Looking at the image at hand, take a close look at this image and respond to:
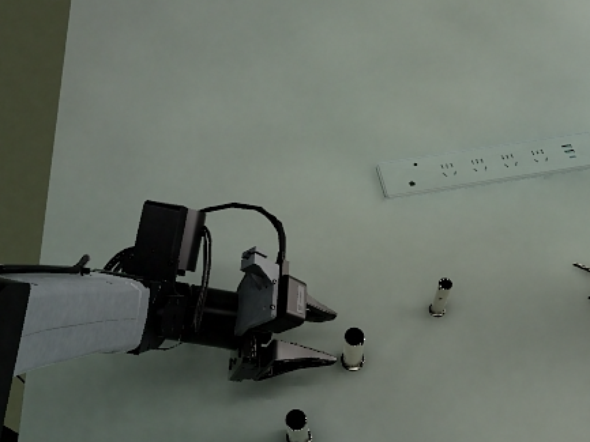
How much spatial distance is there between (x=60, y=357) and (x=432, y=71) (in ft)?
2.35

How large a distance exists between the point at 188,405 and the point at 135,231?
9.56 inches

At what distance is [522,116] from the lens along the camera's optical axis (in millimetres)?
837

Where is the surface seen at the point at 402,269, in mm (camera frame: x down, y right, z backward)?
(58, 128, -706)

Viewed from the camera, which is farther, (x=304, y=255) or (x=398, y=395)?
(x=304, y=255)

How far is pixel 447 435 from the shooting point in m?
0.60

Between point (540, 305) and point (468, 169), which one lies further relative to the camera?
point (468, 169)

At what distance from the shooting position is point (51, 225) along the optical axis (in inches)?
30.30

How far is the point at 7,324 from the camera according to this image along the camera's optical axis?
26.4 cm

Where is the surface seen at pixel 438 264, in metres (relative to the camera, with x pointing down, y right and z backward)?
(0.052, 0.171, -0.708)

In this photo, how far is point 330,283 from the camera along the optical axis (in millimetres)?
701

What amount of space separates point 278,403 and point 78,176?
0.43 m

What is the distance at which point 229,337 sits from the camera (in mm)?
558

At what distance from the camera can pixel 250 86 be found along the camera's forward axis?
0.90 metres

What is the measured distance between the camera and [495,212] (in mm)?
746

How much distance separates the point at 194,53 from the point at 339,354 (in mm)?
557

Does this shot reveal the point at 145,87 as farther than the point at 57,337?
Yes
